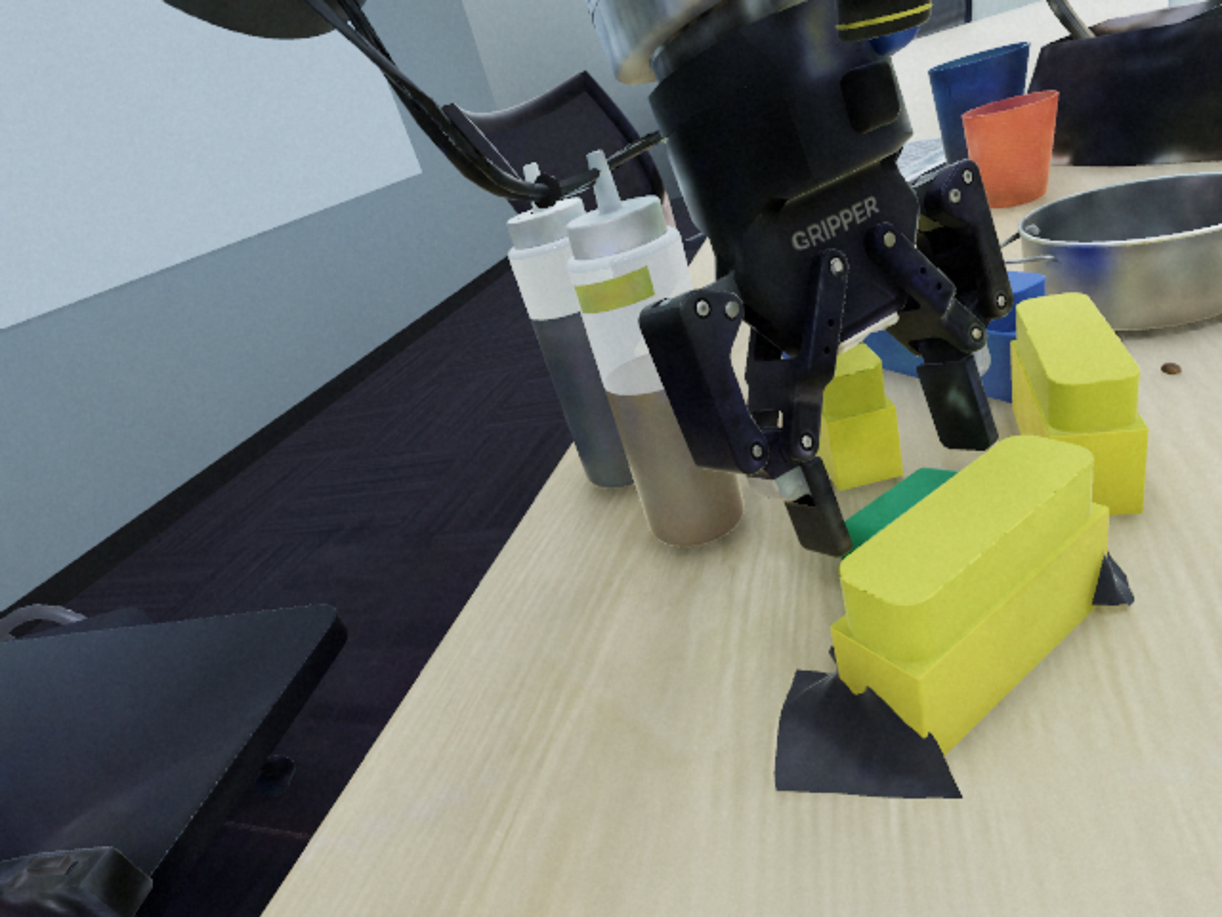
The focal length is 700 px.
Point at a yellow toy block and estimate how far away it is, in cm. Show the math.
Position in the image: (972, 541)
Edge pixels: (855, 694), (1092, 465)
Apparent size = √((1092 − 855)² + (694 − 465)²) = 330 px
Physical size ≈ 9.9 cm
Depth = focal length × physical size ÷ apparent size = 700 × 9.9 ÷ 330 = 21.0 cm
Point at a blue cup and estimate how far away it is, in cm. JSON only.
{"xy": [995, 65], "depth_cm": 63.9}
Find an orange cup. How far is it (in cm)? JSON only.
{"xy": [1011, 127], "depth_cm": 60.3}
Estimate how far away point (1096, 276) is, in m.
0.37
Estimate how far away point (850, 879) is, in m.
0.18
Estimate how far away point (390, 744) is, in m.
0.28
